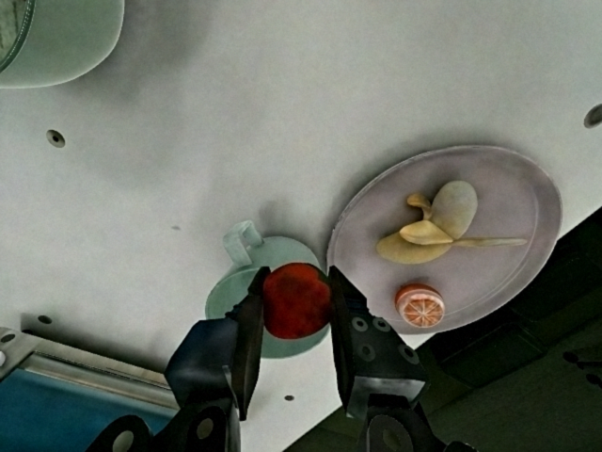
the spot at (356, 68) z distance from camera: 18.3 centimetres.
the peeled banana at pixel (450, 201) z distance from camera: 20.1 centimetres.
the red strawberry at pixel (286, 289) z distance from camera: 10.3 centimetres.
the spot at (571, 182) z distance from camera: 22.7 centimetres.
